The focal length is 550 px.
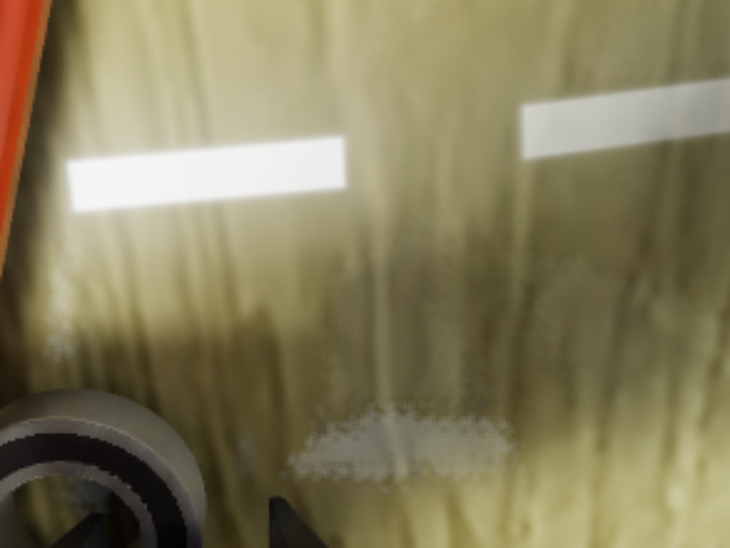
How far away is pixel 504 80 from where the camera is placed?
4.37 inches

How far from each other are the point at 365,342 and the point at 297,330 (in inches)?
0.56

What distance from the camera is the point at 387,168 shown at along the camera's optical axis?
110mm

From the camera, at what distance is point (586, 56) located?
11.4 centimetres

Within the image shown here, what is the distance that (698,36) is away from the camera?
11.8 cm

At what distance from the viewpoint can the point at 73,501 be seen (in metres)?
0.112

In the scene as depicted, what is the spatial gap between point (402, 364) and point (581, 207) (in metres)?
0.046

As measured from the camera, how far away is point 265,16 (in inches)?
3.79

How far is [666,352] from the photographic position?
0.135 meters

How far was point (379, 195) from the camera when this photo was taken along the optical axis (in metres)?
0.111

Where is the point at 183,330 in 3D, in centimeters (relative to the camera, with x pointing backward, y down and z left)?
(-10.8, 1.2, 3.8)

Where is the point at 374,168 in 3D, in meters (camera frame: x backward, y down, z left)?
(-0.109, -0.021, 0.000)

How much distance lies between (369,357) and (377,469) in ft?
0.087

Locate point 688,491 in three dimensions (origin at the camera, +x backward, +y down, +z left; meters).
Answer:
(-0.146, 0.047, -0.066)

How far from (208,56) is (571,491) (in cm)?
12.1

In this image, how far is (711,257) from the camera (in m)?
0.131

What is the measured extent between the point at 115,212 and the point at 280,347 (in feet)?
0.142
